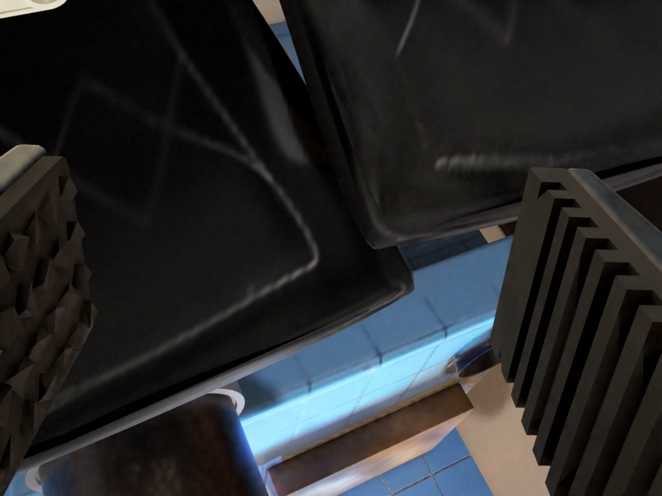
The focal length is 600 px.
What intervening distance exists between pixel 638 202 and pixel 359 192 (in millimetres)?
1178

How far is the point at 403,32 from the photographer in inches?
12.69

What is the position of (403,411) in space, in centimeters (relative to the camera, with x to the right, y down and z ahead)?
(13.8, 31.0, 114.8)

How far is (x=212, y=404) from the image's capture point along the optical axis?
47.4 cm

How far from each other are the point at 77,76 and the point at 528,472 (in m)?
1.402

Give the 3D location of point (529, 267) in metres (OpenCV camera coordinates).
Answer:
(0.021, 0.002, 0.065)

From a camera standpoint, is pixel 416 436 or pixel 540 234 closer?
pixel 540 234

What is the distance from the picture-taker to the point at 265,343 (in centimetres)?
32.4

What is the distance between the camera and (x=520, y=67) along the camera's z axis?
349mm

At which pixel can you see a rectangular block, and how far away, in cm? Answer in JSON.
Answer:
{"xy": [399, 436], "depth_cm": 112.1}

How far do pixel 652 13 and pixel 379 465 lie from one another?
1063mm

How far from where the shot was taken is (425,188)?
0.290 meters

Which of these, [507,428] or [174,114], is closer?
[174,114]

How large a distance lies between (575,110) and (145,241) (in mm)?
258

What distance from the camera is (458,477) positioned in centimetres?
141.8

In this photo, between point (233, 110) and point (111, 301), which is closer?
point (111, 301)

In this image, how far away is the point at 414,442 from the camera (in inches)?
46.83

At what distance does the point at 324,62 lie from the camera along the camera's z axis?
11.40 inches
